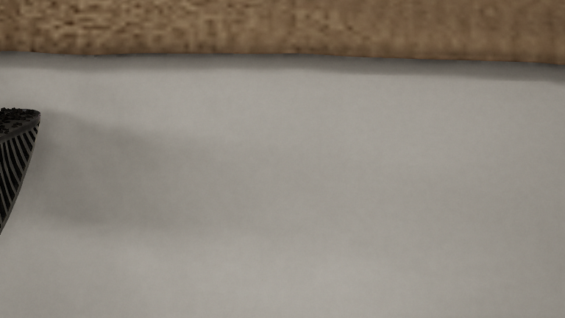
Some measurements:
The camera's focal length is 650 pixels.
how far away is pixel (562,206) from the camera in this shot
19.1 centimeters.
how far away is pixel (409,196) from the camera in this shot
19.3 centimeters.
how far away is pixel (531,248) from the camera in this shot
18.7 centimeters.
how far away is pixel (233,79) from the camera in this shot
20.7 centimeters.
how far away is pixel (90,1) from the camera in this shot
21.0 centimeters.
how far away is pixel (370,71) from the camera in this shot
20.7 centimeters.
